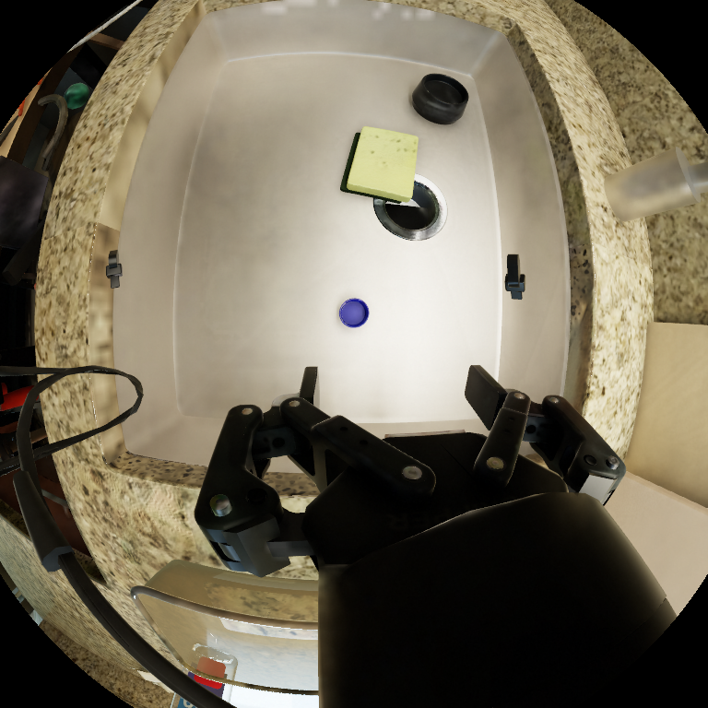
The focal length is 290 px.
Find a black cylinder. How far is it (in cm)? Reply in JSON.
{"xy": [440, 104], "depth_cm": 24.1}
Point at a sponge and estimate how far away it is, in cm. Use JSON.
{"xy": [378, 158], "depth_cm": 25.9}
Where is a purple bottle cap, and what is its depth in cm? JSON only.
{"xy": [351, 312], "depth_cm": 29.5}
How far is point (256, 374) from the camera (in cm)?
29.5
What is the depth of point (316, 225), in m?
0.284
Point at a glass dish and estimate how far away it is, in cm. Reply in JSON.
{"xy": [217, 595], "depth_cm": 13.5}
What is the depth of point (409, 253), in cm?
29.5
